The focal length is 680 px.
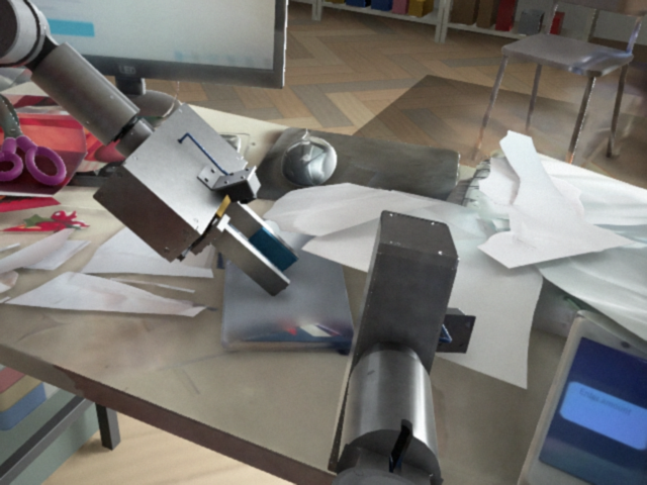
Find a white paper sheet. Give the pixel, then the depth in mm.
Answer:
(351,201), 718 mm

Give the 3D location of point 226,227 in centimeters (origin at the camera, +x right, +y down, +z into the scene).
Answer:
(-8.5, -1.3, 59.8)

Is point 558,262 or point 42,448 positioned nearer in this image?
point 558,262

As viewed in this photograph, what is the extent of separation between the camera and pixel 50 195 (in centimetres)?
74.5

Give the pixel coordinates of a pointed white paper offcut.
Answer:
(117, 293)

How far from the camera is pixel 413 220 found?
1.408ft

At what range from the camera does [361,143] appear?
95.1 centimetres

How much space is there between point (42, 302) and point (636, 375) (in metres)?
0.49

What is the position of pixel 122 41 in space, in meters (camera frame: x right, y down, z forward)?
(-0.282, -0.282, 0.960)

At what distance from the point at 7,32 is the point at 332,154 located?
44.2 centimetres

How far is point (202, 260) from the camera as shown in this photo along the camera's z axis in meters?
0.68

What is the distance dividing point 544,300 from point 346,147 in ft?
1.30

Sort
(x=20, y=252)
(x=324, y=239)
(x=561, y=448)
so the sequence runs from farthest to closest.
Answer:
1. (x=20, y=252)
2. (x=324, y=239)
3. (x=561, y=448)

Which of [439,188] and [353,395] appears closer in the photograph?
[353,395]

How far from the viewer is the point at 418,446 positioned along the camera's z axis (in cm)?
28.1

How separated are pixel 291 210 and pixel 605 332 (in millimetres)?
334

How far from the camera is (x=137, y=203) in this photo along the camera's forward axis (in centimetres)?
54.3

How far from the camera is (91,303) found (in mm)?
614

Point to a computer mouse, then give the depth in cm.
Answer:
(303, 157), 82.6 cm

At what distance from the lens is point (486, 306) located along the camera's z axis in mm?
524
